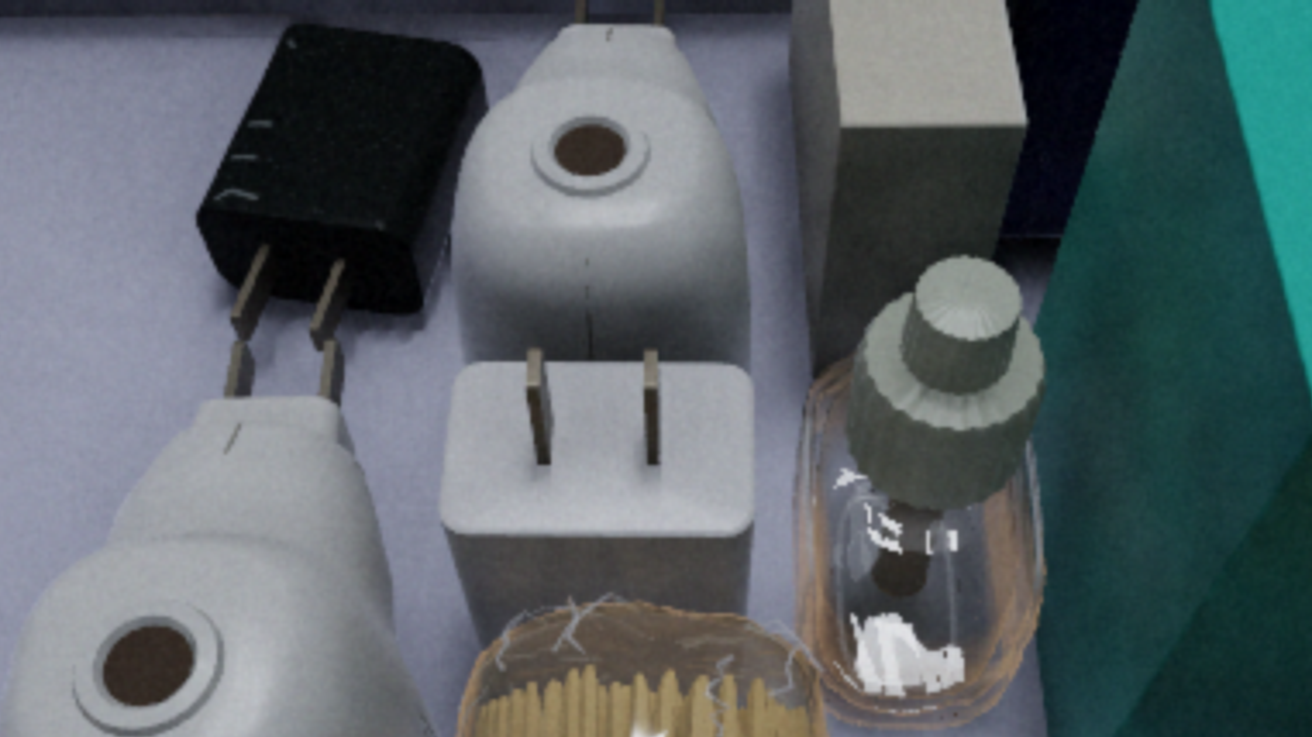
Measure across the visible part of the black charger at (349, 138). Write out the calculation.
Real span ~ 4.5 cm
Endpoints: (299, 299), (382, 34)
Apparent span = sqrt((382 - 299)**2 + (299 - 34)**2) = 278 px
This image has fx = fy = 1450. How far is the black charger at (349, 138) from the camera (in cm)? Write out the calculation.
Depth = focal length * real span / apparent span = 1450 * 4.5 / 278 = 23.5 cm
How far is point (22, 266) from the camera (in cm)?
23.7
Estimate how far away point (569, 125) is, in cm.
17.6
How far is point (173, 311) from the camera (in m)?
0.233
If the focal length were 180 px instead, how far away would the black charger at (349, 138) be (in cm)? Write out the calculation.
Depth = focal length * real span / apparent span = 180 * 4.5 / 278 = 2.9 cm
